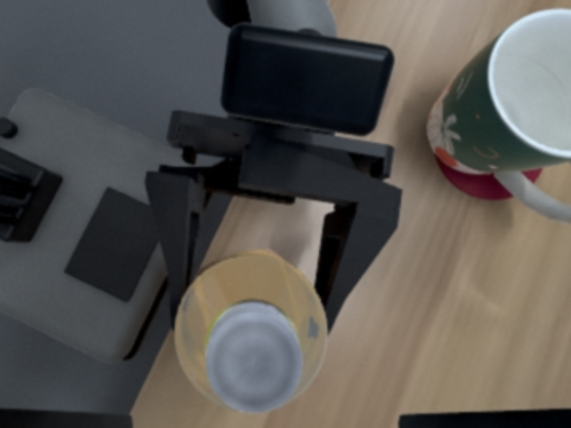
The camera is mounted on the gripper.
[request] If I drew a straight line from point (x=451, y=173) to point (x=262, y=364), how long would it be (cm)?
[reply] 25.5
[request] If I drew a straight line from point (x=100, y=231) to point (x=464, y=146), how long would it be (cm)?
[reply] 71.8
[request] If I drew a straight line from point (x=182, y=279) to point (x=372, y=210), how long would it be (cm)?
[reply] 9.1
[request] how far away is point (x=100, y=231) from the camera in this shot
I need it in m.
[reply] 0.773
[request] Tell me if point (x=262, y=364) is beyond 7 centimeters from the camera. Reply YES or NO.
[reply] YES.
